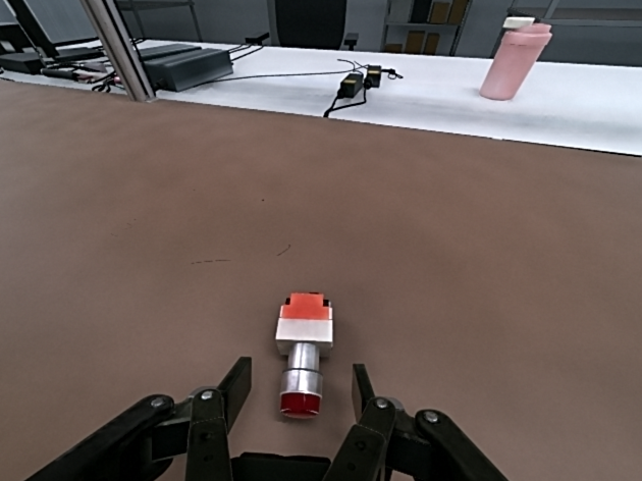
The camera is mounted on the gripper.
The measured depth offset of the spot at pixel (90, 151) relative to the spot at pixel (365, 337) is 222 mm.
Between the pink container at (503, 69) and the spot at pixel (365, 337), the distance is 705 mm.
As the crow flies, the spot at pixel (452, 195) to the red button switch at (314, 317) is 266 mm.
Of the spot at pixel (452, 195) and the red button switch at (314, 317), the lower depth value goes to the red button switch at (314, 317).
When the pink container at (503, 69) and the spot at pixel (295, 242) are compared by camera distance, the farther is the pink container at (503, 69).
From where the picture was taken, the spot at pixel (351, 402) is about 160 mm away.
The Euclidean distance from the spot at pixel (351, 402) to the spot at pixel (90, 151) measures 553 mm.
